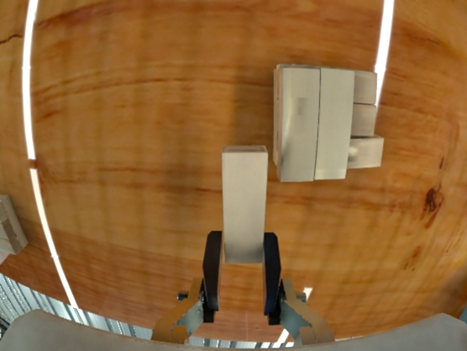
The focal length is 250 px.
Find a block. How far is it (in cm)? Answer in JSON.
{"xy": [13, 219], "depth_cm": 22.7}
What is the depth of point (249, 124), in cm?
19.6
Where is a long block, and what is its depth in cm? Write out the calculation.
Location: (243, 160)
Edges: (222, 204), (265, 204)
Size in pixels = 265 − 222 = 43 px
True size ≈ 2.4 cm
Depth = focal length × true size / size in pixels = 250 × 2.4 / 43 = 14.0 cm
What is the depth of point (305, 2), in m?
0.16
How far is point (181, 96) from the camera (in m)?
0.19
